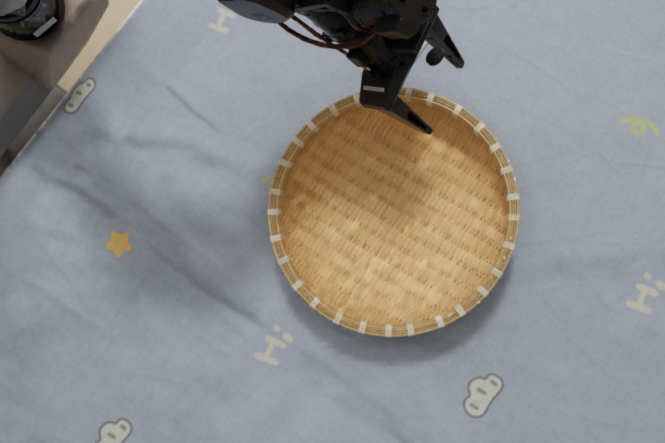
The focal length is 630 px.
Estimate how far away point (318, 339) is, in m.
0.77
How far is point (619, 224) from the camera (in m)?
0.76
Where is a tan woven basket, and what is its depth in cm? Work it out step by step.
Position in the image: (435, 248)
Edge pixels: (268, 226), (519, 200)
Apparent size = sqrt((519 - 268)^2 + (226 - 200)^2) = 252 px
True size ≈ 28.2 cm
Depth = focal length * true size / apparent size = 630 * 28.2 / 252 = 70.5 cm
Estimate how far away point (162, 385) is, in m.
0.77
